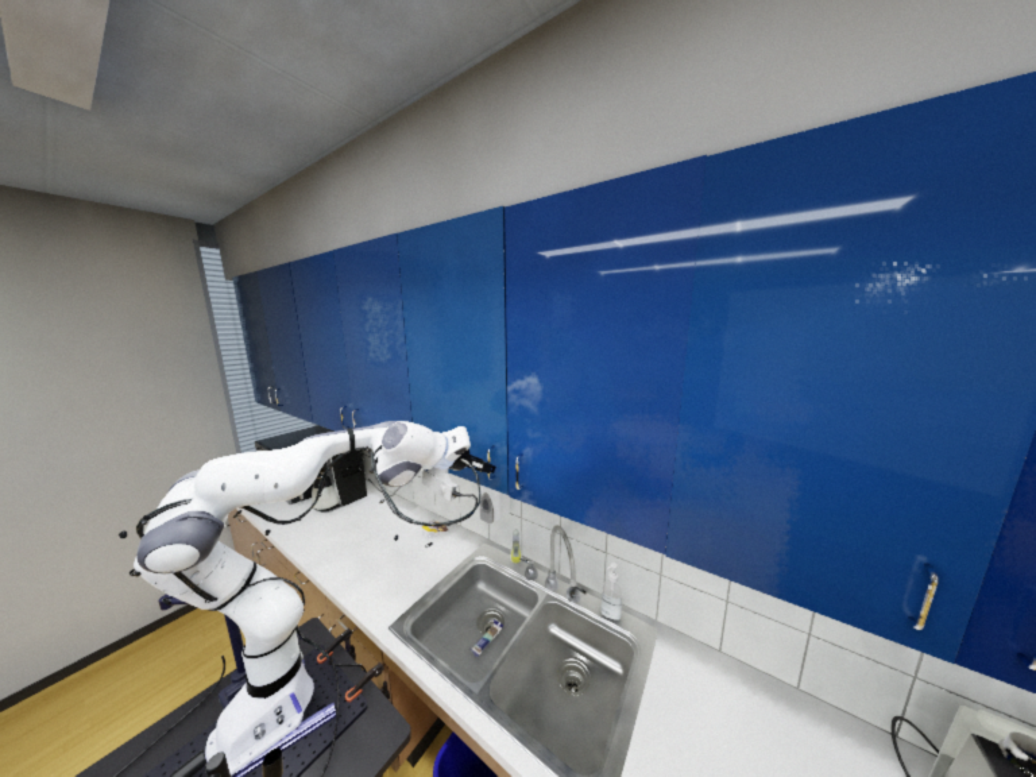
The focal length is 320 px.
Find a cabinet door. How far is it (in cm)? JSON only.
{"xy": [615, 313], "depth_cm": 71.2}
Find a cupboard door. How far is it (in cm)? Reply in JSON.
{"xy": [324, 292], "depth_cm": 142.2}
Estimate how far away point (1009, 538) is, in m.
0.454
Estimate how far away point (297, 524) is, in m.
1.784
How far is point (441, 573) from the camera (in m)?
1.422
